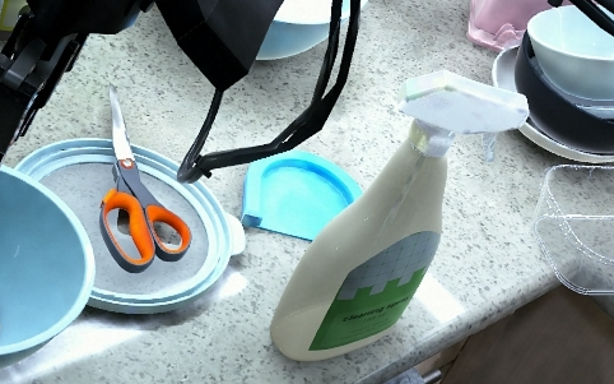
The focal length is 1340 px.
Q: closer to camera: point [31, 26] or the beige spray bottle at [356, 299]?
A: Point [31, 26]
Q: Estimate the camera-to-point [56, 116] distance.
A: Roughly 116.5 centimetres
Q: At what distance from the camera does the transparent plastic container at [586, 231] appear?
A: Roughly 129.5 centimetres
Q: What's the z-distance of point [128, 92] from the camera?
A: Roughly 122.1 centimetres
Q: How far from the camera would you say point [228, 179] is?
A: Roughly 118.3 centimetres
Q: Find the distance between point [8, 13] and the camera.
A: Roughly 118.5 centimetres
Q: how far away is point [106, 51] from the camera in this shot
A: Roughly 125.3 centimetres
